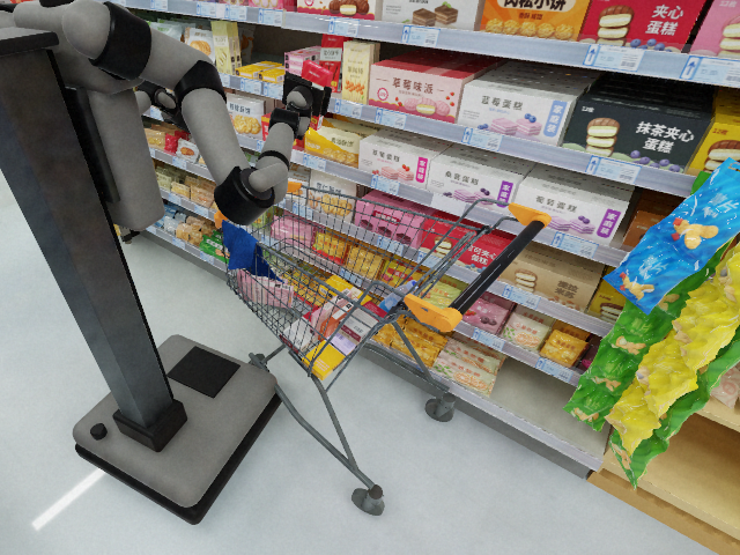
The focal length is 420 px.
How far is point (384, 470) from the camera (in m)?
1.380
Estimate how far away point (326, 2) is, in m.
1.106
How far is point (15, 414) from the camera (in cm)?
153.7
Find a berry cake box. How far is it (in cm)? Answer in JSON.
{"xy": [377, 149], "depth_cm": 123.2}
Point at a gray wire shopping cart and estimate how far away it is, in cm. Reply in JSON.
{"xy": [464, 302], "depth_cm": 71.5}
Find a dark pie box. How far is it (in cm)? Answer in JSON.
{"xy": [673, 130], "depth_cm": 81.0}
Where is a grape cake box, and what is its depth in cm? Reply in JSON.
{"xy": [596, 211], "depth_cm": 96.1}
